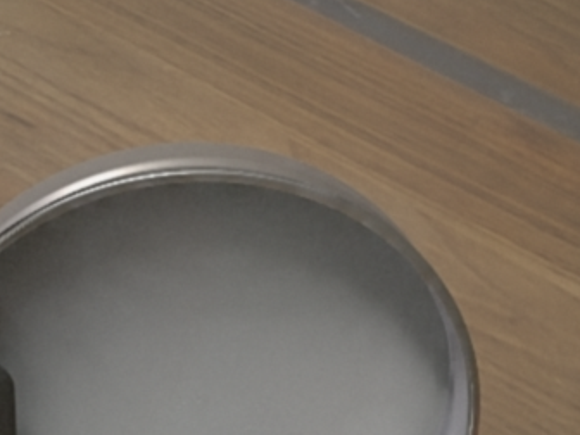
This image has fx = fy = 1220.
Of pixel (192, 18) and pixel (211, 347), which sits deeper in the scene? pixel (192, 18)
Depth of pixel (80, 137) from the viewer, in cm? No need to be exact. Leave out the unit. 44
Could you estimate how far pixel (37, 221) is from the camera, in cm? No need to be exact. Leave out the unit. 16
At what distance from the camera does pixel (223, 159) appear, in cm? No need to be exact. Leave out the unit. 17
